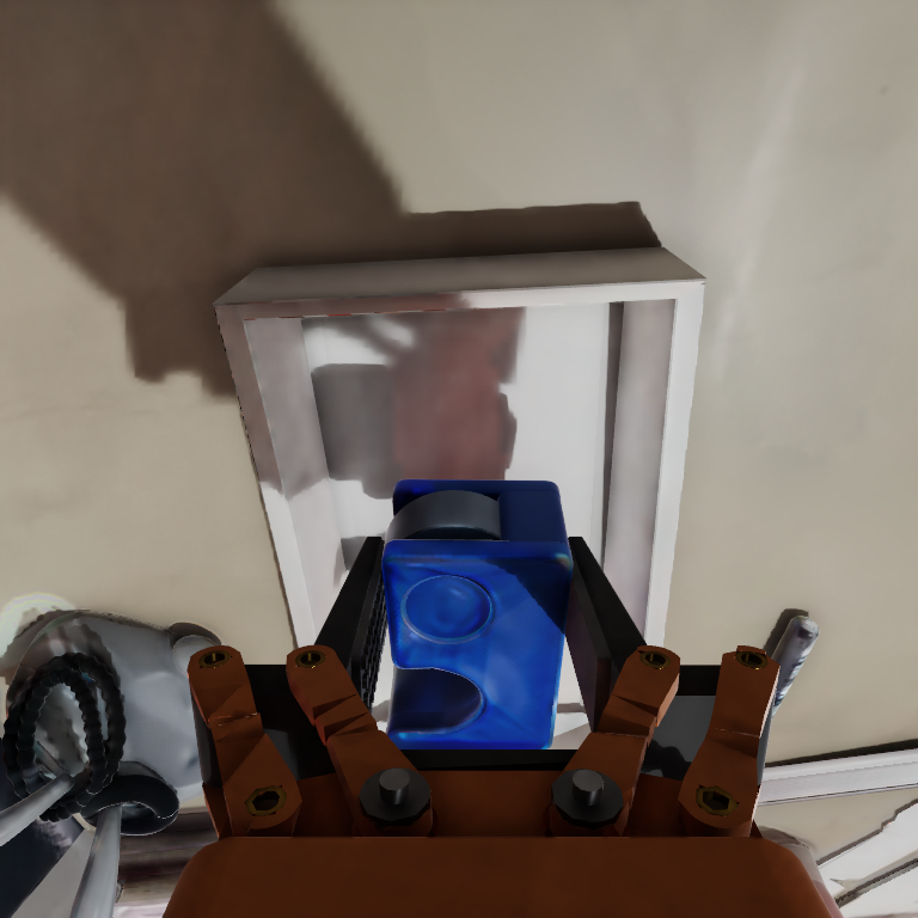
The TCP, moving up or down in the tool frame to center on the black hair ties at (23, 782), needs to go eleven centimetres down.
Along its own axes, the gripper should go toward the silver ruler by sixteen centimetres to the right and sixteen centimetres down.
Relative to the gripper, the black hair ties at (23, 782) are on the left.
